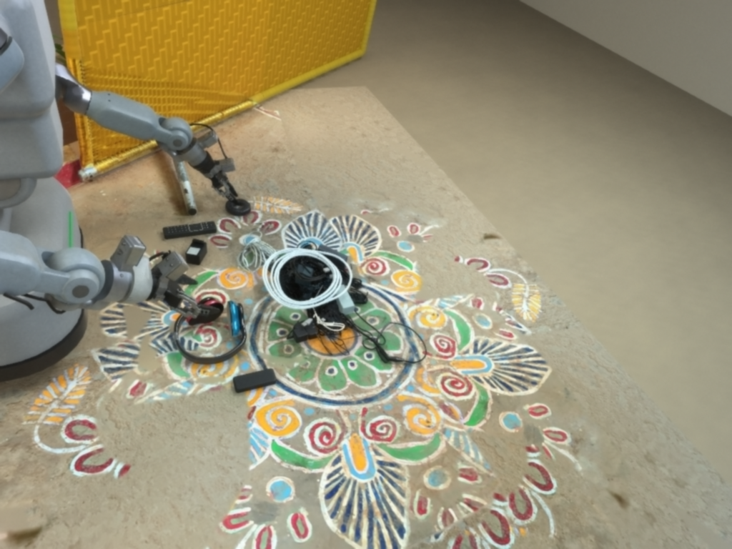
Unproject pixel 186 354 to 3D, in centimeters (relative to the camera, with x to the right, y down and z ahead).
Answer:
(-43.3, 19.3, 136.1)

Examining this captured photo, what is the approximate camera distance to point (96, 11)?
1.624m

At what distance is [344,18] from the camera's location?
2768 mm

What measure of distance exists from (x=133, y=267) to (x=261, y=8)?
1566 millimetres

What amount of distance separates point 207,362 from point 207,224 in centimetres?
56.1

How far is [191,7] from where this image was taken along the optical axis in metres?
1.916

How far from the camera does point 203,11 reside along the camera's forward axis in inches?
77.51

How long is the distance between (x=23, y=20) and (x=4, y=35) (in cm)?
7.7

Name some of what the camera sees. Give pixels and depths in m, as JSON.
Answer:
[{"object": "white cable coil", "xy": [296, 252], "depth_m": 1.634}, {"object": "black remote", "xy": [176, 231], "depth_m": 1.726}, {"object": "black adapter", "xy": [193, 256], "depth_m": 1.631}, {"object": "black headphones", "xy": [233, 324], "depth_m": 1.427}, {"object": "small black plug", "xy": [306, 332], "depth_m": 1.467}]

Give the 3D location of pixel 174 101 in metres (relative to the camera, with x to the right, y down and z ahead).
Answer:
(-0.702, -0.634, 2.057)

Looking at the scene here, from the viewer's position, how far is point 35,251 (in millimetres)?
921

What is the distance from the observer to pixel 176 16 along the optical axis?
187.9 cm

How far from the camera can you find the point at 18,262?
86.8 cm

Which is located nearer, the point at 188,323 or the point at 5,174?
the point at 5,174

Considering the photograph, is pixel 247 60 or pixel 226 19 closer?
pixel 226 19

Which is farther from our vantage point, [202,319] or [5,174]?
[202,319]

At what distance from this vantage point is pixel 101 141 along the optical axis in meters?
1.873

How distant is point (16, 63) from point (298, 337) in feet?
2.764
